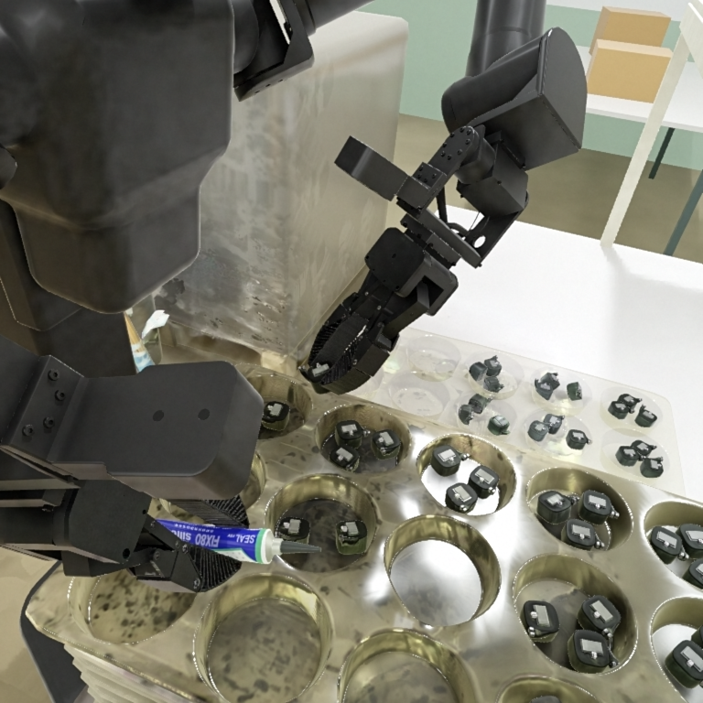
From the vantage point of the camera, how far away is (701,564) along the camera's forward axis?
0.536 meters

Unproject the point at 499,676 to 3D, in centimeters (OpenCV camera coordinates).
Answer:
(11.5, 25.2, 43.3)

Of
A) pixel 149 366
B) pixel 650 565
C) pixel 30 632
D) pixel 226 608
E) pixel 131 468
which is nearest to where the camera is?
pixel 131 468

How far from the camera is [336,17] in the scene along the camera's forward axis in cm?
68.4

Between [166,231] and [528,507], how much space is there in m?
0.482

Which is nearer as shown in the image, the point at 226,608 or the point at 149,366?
the point at 149,366

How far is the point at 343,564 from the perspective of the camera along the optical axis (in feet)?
1.750

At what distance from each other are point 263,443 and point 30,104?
1.201ft

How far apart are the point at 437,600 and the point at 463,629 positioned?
53 mm

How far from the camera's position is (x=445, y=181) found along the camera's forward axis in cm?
48.7

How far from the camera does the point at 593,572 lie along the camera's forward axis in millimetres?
516

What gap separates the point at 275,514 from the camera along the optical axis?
0.557 m

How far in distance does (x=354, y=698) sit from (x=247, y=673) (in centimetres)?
8.8

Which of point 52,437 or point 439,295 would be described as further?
point 439,295

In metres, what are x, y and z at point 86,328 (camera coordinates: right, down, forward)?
(-0.365, -0.032, 0.768)

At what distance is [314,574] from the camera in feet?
1.607

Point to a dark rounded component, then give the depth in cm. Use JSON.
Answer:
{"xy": [685, 671], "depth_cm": 45.7}

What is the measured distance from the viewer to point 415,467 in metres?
0.594
